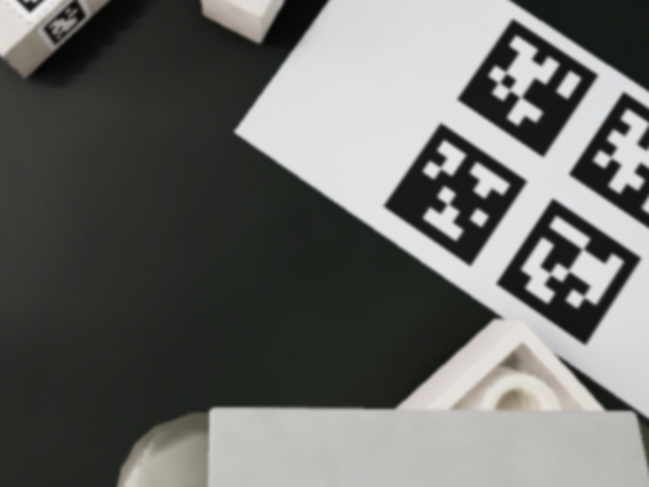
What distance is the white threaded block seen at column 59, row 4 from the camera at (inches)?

10.8

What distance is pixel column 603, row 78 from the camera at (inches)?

13.1

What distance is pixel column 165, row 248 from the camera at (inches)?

11.9

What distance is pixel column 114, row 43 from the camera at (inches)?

12.1

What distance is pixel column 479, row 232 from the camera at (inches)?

12.6

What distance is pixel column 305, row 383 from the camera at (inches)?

12.0

